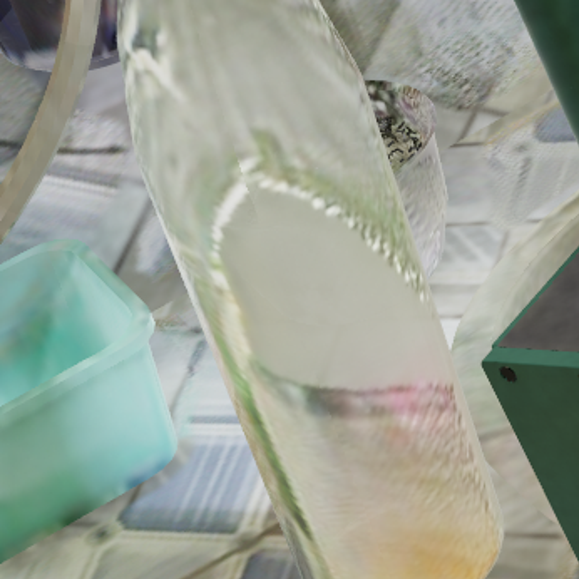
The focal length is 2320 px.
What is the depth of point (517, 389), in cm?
60.6
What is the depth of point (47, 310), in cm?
99.5
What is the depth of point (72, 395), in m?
0.901
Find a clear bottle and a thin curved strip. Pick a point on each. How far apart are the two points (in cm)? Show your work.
Clear bottle: pixel (297, 139), depth ≈ 69.7 cm
Thin curved strip: pixel (61, 102), depth ≈ 84.1 cm
Offset across the image ≈ 9.7 cm
Depth offset = 84.1 − 69.7 = 14.4 cm
Distance = √(offset across the image² + depth offset²) = √(9.7² + 14.4²) = 17.4 cm
